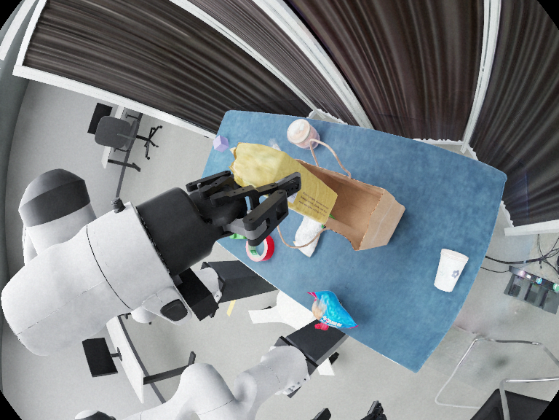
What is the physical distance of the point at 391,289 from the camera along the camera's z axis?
1.772ft

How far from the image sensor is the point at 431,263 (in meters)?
0.488

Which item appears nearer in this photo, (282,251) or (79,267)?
(79,267)

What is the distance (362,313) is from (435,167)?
0.450 meters

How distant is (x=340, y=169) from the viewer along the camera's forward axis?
67.7cm

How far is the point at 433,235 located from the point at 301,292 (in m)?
0.435

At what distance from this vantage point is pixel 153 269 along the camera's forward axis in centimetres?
15.3

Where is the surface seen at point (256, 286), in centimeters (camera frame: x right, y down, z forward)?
(-11.8, 39.6, 113.1)

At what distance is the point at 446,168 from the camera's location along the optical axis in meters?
0.486

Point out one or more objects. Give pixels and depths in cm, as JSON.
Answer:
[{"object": "white cup", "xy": [444, 275], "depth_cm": 41.8}, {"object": "yellow snack package", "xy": [250, 159], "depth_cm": 23.5}, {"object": "blue snack bag", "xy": [326, 309], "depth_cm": 55.0}, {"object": "brown paper bag", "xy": [373, 226], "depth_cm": 36.8}]

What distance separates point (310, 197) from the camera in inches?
11.52

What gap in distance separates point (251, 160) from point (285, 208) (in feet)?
0.208

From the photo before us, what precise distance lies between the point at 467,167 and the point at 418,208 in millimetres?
182

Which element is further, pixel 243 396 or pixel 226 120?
pixel 226 120

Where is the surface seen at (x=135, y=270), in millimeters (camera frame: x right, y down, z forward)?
(-107, 45, 143)

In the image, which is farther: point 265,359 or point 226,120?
point 226,120

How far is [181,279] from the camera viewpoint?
0.218 metres

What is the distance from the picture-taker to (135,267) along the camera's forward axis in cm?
14.3
